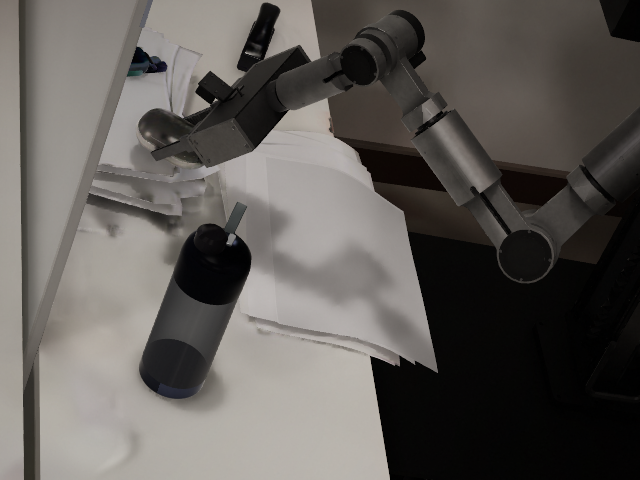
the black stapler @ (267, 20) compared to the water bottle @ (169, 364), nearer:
The water bottle
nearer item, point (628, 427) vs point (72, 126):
Point (72, 126)
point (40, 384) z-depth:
2.34 m
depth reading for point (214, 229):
2.26 m
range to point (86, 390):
2.35 m
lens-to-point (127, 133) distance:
2.59 m
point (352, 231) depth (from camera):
2.68 m
